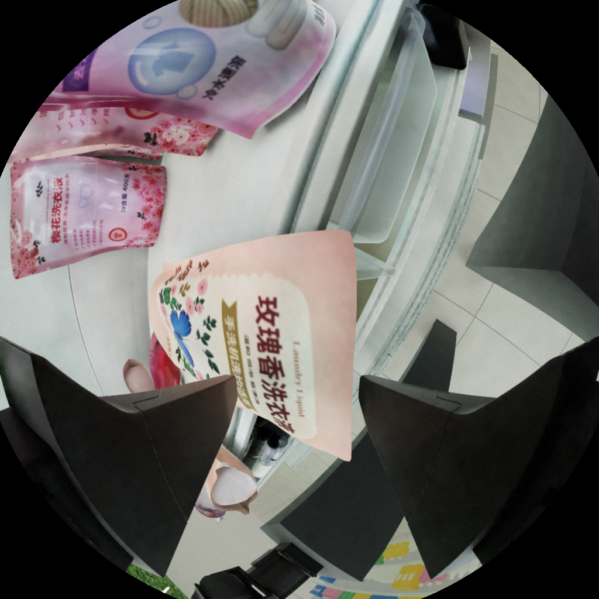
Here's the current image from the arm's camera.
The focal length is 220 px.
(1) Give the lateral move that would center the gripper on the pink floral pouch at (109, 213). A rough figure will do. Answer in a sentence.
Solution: I'd say 8 inches to the left.
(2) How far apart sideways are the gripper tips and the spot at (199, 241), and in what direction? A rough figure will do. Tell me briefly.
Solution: About 3 inches to the left, I think.
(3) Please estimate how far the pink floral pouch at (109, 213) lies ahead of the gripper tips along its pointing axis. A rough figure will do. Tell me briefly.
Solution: Close to 4 inches.
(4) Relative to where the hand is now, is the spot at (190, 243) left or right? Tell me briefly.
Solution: The spot at (190, 243)? left.
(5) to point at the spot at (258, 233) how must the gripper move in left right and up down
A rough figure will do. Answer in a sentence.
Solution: Translate 1 inch to the left and 3 inches up.
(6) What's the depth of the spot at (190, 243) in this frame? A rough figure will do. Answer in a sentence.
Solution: It's roughly 6 inches from the lens.
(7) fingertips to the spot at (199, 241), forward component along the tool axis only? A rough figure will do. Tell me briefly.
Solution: About 3 inches, forward only.
